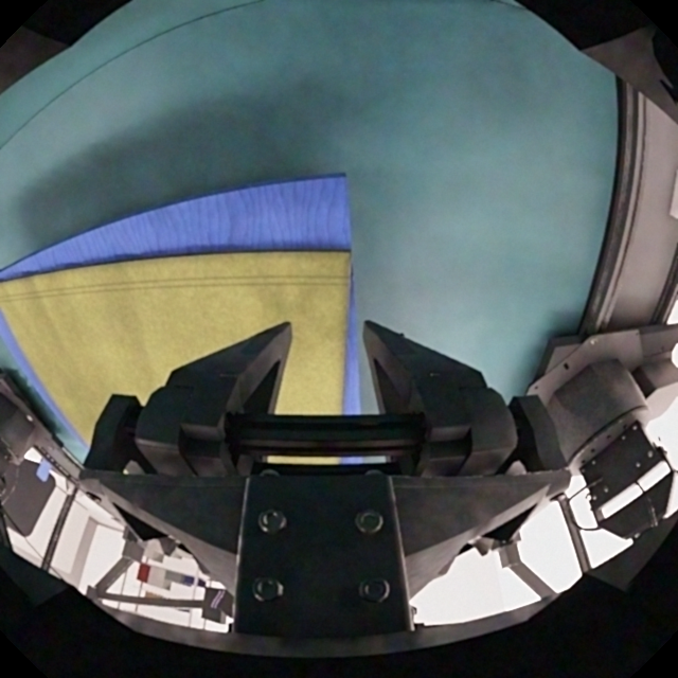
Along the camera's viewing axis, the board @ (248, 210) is 0.14 metres out.
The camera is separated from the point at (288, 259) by 0.15 metres.
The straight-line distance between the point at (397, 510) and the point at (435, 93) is 0.22 metres.
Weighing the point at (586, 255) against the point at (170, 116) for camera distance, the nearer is the point at (170, 116).
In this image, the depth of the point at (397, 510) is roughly 0.05 metres.
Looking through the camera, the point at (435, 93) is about 0.15 metres away.
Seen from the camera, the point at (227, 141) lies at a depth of 0.17 metres.
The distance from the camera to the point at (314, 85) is 0.15 metres.
